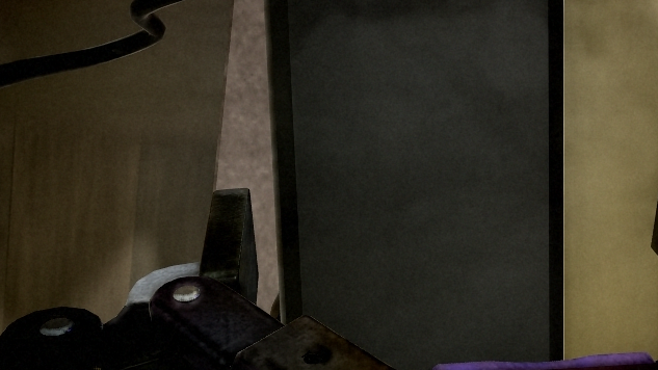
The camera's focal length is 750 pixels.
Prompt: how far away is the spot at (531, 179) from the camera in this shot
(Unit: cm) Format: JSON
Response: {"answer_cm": 16.2}

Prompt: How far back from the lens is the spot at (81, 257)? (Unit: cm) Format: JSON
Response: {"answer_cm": 93.8}

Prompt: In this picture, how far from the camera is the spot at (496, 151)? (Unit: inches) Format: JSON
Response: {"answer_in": 6.3}

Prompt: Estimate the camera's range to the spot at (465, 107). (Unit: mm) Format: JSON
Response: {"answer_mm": 159}

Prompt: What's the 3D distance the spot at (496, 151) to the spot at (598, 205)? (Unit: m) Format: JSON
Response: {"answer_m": 0.053}

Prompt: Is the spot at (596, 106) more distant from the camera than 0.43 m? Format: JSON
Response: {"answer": false}

